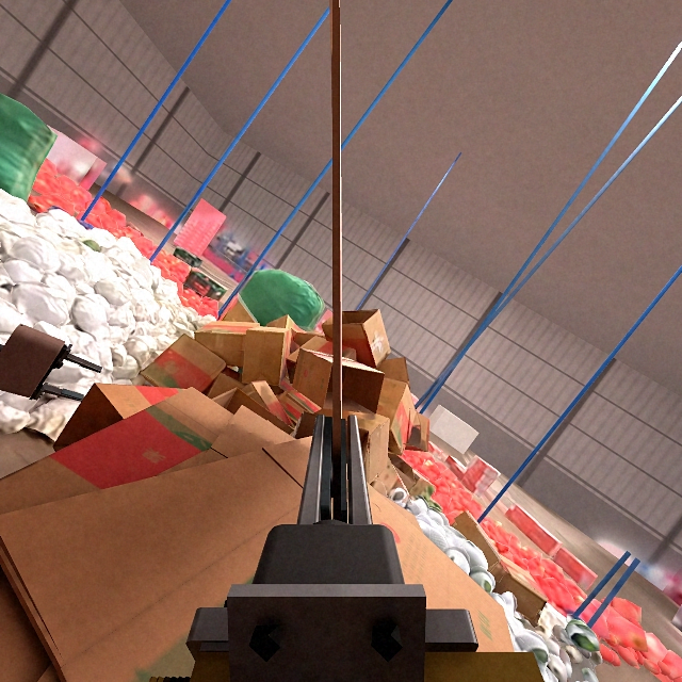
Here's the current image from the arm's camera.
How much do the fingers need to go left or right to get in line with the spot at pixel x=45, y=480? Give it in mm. Left by 232 mm
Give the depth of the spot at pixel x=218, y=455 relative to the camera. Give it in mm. Approximately 413 mm
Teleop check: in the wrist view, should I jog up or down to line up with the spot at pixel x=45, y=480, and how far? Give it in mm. Down by 116 mm
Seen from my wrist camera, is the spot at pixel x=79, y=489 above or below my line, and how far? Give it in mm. Down by 133 mm
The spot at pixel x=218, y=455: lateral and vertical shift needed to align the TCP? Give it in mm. Left by 149 mm; down by 218 mm
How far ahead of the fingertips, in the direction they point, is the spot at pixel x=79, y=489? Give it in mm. Approximately 69 mm
